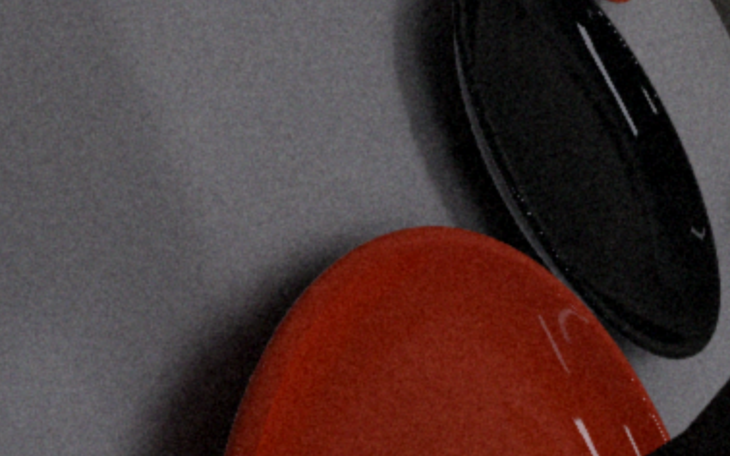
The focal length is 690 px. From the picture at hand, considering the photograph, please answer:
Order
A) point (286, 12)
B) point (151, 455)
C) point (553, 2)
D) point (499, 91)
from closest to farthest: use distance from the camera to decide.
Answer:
point (151, 455) → point (286, 12) → point (499, 91) → point (553, 2)

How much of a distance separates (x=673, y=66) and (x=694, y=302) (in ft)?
0.653

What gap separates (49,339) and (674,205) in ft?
0.820

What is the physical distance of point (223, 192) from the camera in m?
0.131

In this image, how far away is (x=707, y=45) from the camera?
0.486 meters

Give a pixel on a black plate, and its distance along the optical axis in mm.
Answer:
(640,192), 276 mm

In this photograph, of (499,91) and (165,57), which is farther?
(499,91)

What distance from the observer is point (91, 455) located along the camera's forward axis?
0.094 metres

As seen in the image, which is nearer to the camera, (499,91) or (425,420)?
(425,420)

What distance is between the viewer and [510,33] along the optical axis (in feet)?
0.804

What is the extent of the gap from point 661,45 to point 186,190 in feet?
1.153

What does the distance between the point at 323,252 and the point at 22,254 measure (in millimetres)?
63

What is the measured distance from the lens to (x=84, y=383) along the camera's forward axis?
0.097 m

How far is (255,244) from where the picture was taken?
0.132 m

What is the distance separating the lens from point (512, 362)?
169 mm

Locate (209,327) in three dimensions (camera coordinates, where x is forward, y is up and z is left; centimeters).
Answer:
(11.7, -1.7, 2.7)

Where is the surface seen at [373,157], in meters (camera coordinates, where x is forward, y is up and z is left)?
(0.170, 0.017, -0.002)

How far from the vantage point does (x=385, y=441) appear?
0.129m
